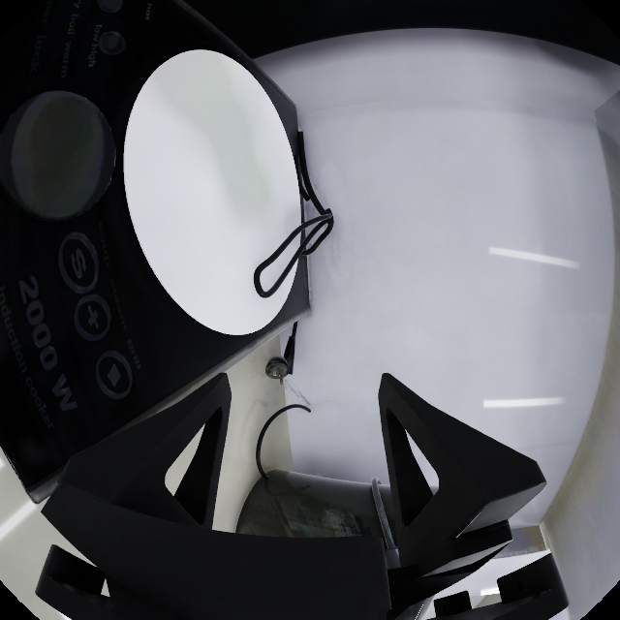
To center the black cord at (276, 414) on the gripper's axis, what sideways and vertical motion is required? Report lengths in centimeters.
4.7 cm left, 24.0 cm down

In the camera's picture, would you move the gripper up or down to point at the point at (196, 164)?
up

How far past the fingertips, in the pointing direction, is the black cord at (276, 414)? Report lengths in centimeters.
approx. 18.9 cm

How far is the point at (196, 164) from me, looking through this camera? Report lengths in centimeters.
approx. 18.4 cm

